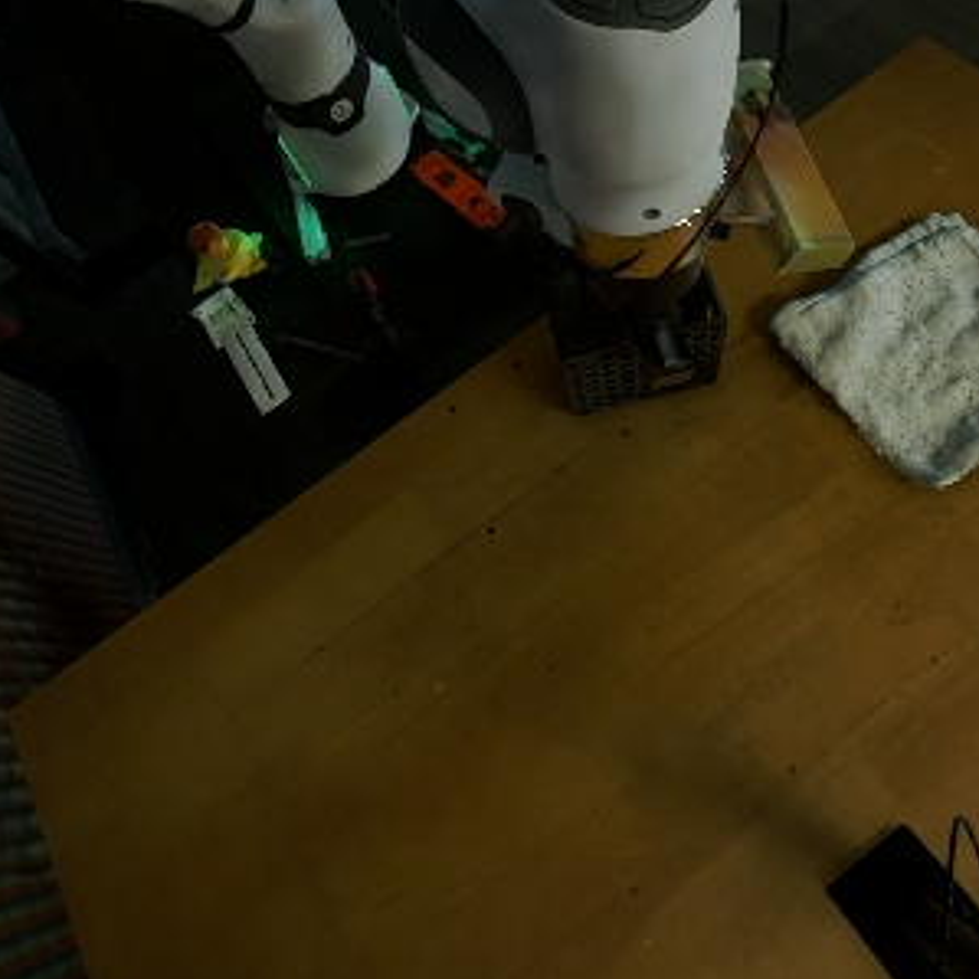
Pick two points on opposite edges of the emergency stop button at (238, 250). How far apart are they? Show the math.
Actual size ~ 9.3 cm
Opposite edges: (196, 257), (274, 246)
Size in pixels = sqrt((274 - 196)**2 + (257 - 246)**2) = 79 px
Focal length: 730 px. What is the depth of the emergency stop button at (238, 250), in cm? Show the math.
Distance from the camera = focal length * actual size / size in pixels = 730 * 9.3 / 79 = 85.9 cm
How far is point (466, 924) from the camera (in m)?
0.588
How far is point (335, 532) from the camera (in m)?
0.736
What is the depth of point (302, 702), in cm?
68.3
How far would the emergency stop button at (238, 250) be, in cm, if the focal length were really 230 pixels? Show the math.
Distance from the camera = focal length * actual size / size in pixels = 230 * 9.3 / 79 = 27.1 cm
